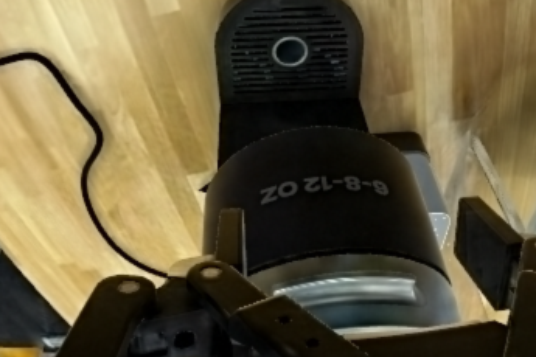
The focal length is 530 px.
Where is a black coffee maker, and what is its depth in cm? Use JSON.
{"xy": [294, 53], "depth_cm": 45.7}
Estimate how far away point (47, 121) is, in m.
0.490
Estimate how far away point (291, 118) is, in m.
0.435
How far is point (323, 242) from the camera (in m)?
0.200
